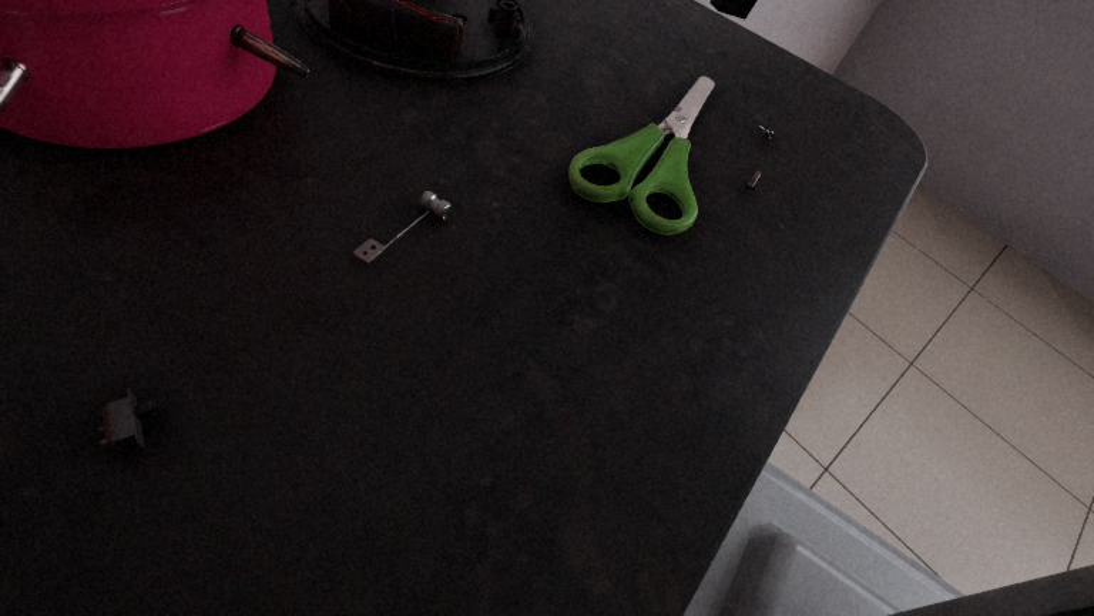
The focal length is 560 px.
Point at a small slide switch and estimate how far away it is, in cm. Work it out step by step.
Pixel: (118, 427)
Opposite edges: (114, 449), (135, 396)
Size in the image = √((135 - 114)² + (449 - 396)²) = 57 px
Actual size ≈ 1.4 cm
Distance = focal length × actual size / size in the image = 560 × 1.4 / 57 = 13.8 cm
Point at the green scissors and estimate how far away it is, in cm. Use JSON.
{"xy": [674, 177], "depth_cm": 23.8}
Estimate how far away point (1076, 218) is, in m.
1.461
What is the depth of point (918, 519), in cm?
100.1
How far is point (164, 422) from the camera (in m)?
0.142
